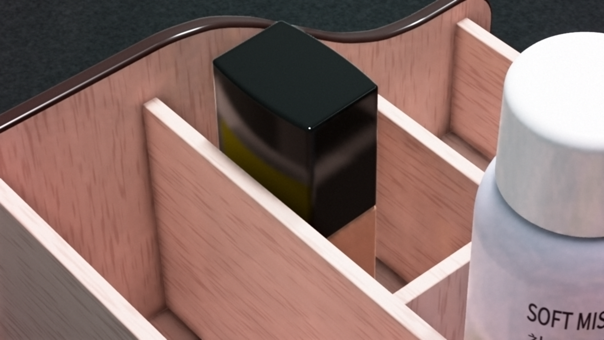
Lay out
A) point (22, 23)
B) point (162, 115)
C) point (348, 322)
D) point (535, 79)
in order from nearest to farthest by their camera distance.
point (535, 79) → point (348, 322) → point (162, 115) → point (22, 23)

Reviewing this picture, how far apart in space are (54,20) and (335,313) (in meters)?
0.30

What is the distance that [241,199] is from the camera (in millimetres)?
401

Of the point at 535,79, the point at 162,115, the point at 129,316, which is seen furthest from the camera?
the point at 162,115

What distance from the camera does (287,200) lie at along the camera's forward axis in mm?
401

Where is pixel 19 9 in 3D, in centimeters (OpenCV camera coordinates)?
(-11.5, -6.5, 65.5)

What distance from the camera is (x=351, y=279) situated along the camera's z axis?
375mm

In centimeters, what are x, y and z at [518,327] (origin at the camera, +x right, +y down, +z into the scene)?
(4.6, 3.4, 34.5)

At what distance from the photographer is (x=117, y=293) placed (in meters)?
0.36

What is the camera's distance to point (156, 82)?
420 mm

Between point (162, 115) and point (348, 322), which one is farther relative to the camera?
point (162, 115)

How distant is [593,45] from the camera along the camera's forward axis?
1.078ft

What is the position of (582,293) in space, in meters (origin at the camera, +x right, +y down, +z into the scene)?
(0.058, 0.025, 0.332)

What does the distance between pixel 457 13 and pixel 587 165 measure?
0.19m

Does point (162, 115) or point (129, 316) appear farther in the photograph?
point (162, 115)

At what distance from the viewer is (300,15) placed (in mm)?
648

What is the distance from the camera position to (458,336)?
1.406 ft

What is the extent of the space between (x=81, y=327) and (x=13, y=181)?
0.05m

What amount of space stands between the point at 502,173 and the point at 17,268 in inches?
5.01

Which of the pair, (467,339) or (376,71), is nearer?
(467,339)

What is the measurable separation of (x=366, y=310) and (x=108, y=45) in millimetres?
289

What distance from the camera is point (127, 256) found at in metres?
0.45
